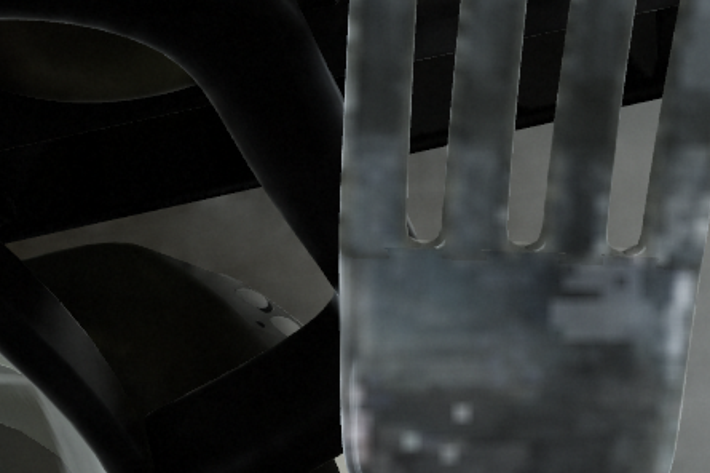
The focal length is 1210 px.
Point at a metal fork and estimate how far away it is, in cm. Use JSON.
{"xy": [567, 393], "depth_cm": 9.1}
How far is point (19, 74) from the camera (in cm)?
32.7
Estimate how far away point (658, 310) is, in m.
0.088
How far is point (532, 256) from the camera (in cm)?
8.6
